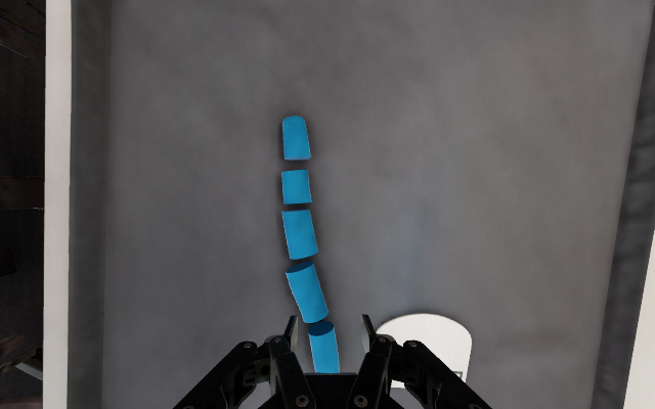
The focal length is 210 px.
Question: What's the spacing between the jaw tips and the blue cylinder @ column 315, row 331?
Answer: ~2.0 in

Question: My fingers vs the point at column 636, row 380: how far apart, left to right?
Answer: 15.9 in right

Question: Estimate the straight-line distance from the gripper tips to the point at column 642, row 148.
Answer: ~16.2 in

Question: My fingers vs the point at column 326, row 346: how far apart, left to right?
Answer: 0.1 in left

Question: Based on the wrist camera, what up or down move of the end effector aligns it with the point at column 636, row 380?
Answer: 4.7 in down

